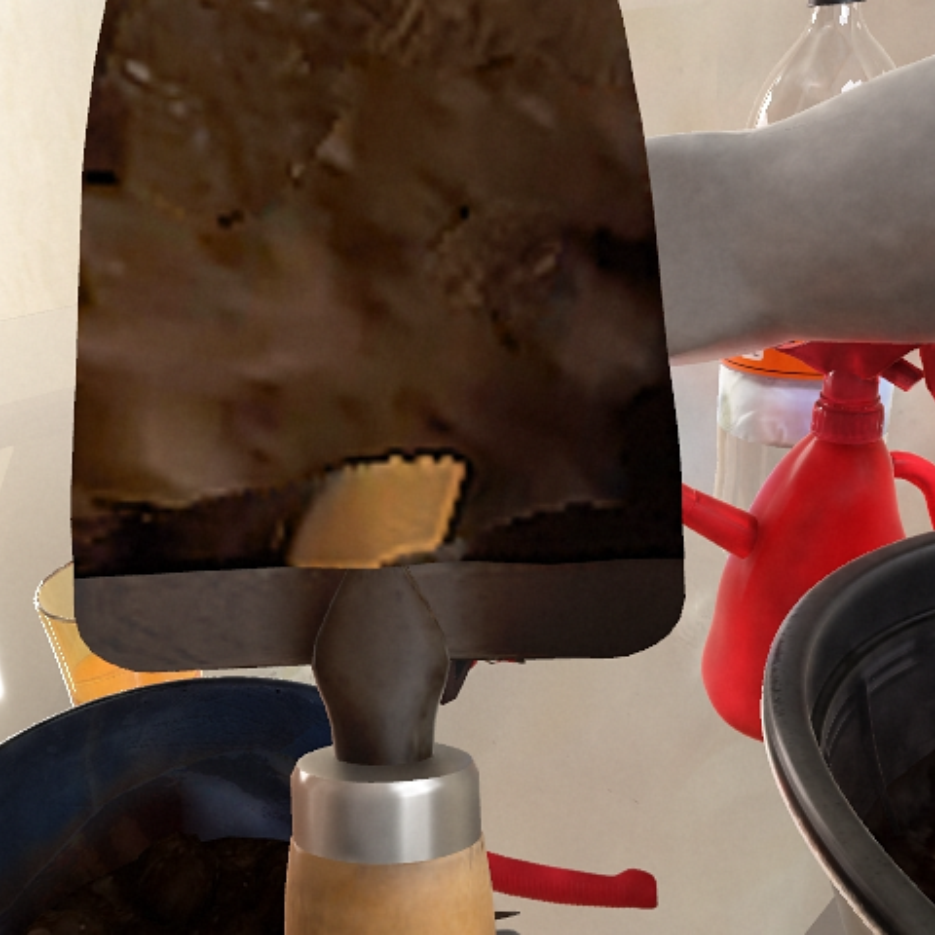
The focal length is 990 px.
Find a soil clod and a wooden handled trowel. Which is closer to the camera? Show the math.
Soil clod: at (176, 861), depth: about 32.9 cm
Wooden handled trowel: at (433, 226), depth: about 10.3 cm
Comparison: 10.3 < 32.9
Closer: wooden handled trowel
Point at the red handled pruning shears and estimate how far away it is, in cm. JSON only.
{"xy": [608, 891], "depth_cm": 41.5}
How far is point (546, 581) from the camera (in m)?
0.101
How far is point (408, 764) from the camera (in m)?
0.093
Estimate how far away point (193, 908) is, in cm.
32.3
